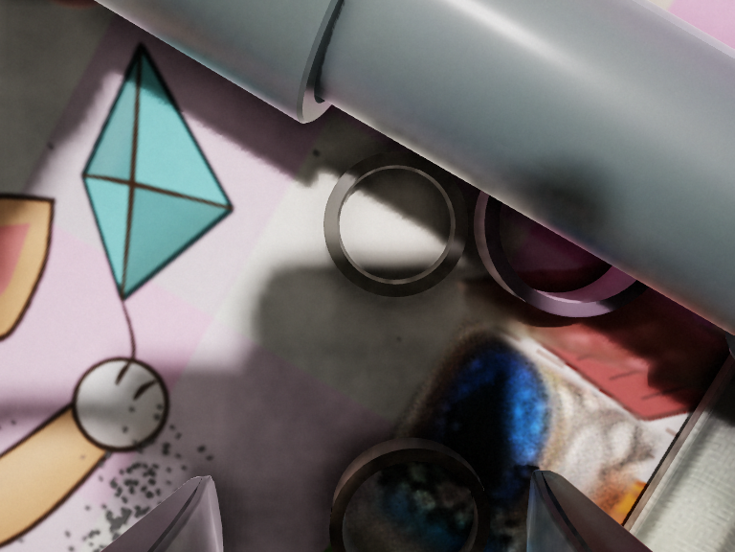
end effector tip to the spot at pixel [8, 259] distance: 2.7 inches
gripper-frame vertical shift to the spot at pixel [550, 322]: 0.9 inches up
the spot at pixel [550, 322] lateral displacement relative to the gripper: 1.1 inches right
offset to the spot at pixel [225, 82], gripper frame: 0.9 inches left, 2.3 inches up, 1.1 inches forward
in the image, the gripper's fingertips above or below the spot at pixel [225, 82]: below
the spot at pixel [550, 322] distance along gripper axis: 0.6 inches
